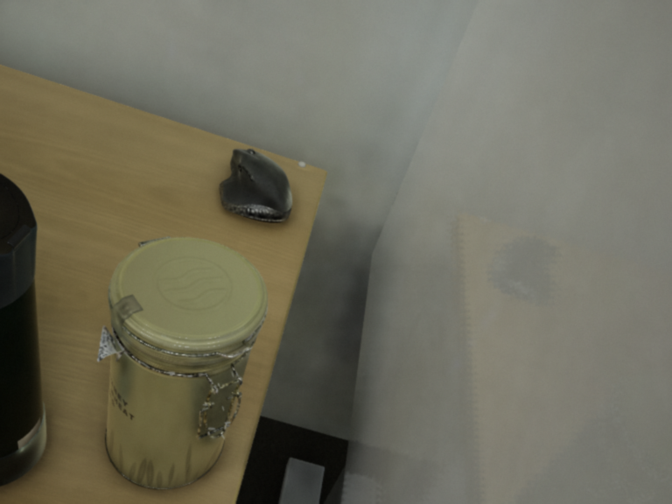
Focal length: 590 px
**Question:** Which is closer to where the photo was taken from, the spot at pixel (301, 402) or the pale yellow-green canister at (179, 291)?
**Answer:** pale yellow-green canister at (179, 291)

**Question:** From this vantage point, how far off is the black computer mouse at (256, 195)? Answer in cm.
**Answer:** 68.1

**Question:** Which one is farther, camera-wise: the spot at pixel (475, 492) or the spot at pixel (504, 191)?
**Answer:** spot at pixel (504, 191)

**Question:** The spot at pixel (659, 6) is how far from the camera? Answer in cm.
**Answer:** 23.7

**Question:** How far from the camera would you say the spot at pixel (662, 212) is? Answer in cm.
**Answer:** 19.5

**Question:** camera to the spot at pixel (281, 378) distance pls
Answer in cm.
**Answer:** 127.3

